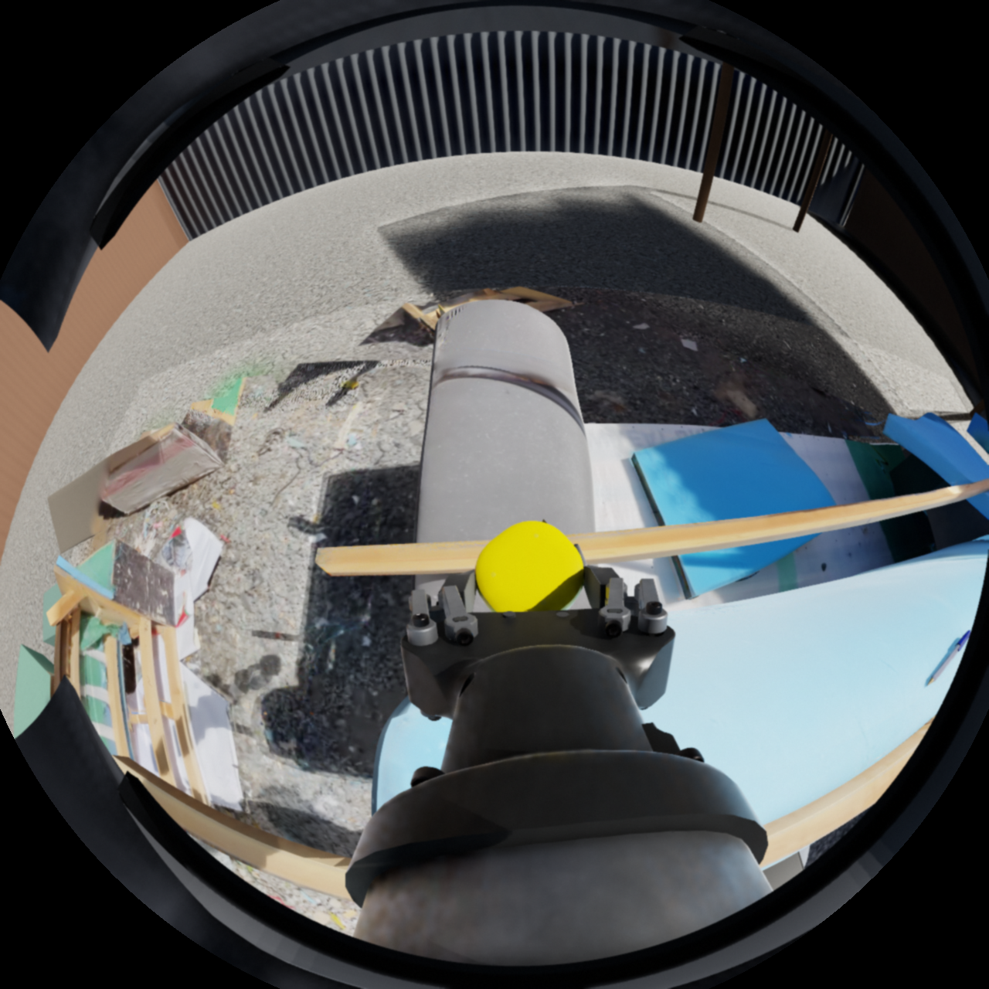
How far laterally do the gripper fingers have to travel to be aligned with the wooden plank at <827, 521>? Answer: 41.9 centimeters to the right
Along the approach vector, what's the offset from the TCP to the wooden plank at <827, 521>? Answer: 15.4 centimeters
